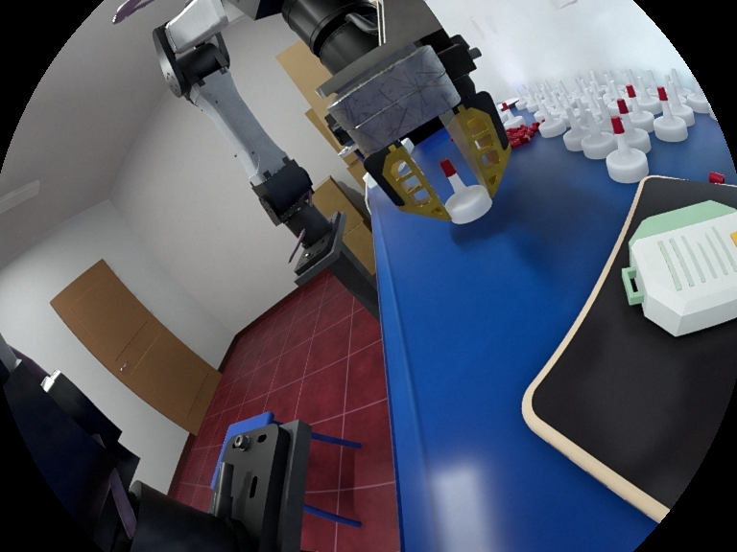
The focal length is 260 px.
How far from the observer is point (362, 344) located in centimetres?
152.3

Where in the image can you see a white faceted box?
(665,264)

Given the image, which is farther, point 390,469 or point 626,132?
point 390,469

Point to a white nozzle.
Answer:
(464, 203)

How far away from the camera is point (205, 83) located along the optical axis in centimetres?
25.2

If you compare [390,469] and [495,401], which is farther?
[390,469]

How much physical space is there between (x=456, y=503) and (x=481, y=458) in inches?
0.76

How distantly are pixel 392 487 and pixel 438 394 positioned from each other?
94.9 centimetres

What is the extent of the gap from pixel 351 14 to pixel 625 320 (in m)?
0.201

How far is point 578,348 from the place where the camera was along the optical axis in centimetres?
6.9

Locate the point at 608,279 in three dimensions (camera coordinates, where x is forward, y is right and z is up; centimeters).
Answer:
(7.5, 9.6, -0.1)

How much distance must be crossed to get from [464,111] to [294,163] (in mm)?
319

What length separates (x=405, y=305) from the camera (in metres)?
0.177

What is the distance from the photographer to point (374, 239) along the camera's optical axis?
0.310 m

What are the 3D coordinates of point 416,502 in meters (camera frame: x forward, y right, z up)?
(0.073, 0.019, -0.087)

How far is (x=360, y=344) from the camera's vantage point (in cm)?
153.5

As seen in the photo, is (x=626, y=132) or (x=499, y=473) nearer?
(x=499, y=473)

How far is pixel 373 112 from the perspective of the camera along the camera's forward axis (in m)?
0.073

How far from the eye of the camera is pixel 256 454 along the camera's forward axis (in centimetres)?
12.6
